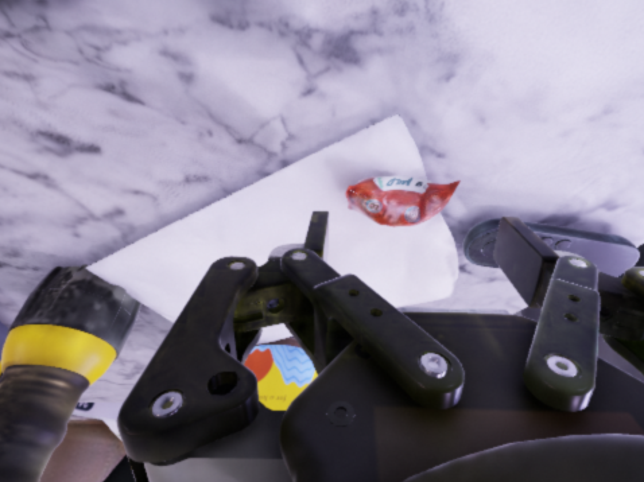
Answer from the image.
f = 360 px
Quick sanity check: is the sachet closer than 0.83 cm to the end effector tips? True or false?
false
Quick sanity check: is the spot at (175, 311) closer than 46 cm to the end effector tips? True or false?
true
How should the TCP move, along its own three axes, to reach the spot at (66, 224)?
19.9 cm left / 2.0 cm down / 4.5 cm forward
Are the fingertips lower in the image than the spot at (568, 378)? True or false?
false
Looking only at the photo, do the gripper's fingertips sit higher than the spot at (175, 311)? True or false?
true
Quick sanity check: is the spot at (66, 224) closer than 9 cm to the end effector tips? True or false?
false
